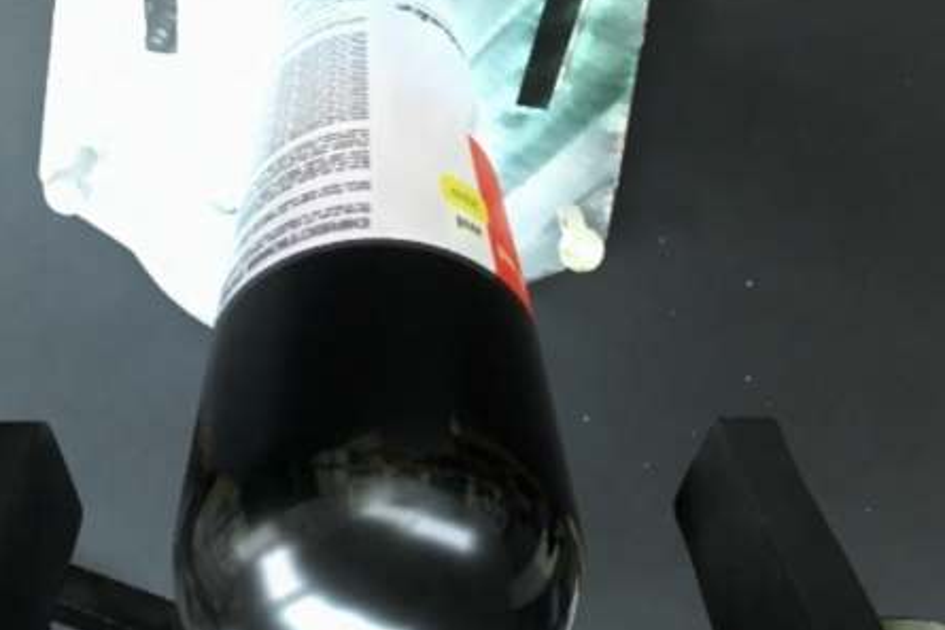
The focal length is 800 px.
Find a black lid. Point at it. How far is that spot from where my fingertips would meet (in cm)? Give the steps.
Where the fingertips would meet: pixel (383, 393), depth ≈ 12.0 cm
Black lid: pixel (404, 406), depth ≈ 8.8 cm
Forward = object depth - fingertip depth = 8.8 - 12.0 = -3.2 cm
Right of the fingertips ≈ 0.2 cm
Down from the fingertips ≈ -0.1 cm
Total distance = sqrt(forward^2 + right^2 + down^2) = sqrt((-3.2)^2 + 0.2^2 + (-0.1)^2) = 3.2 cm
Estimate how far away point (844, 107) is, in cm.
26.8
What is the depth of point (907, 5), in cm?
24.6
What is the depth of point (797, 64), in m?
0.26
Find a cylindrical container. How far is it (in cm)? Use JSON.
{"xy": [330, 155], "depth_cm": 13.0}
